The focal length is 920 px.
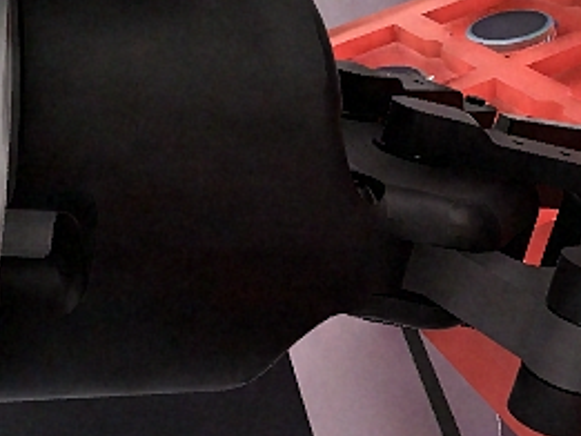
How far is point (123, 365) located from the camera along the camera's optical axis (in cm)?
12.9

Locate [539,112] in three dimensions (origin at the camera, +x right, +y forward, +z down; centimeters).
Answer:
(11.2, 41.1, -4.7)

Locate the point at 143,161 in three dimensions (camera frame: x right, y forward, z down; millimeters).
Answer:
(-18, 115, -7)

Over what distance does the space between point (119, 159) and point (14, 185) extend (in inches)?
0.50

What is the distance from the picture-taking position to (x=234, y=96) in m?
0.12

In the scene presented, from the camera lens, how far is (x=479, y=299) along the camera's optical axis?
13.3 centimetres

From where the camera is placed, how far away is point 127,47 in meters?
0.12

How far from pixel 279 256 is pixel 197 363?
0.02 meters

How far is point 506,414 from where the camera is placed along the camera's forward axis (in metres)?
0.34

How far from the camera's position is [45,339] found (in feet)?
0.39

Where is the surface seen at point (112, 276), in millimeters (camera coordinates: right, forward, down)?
(-22, 117, 8)

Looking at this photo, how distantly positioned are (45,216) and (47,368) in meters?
0.02

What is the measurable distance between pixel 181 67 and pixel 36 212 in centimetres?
2.6

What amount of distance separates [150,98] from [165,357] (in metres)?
0.04

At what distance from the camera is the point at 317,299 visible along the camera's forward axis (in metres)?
0.13

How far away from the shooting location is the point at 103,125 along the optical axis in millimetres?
113

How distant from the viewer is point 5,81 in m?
0.10
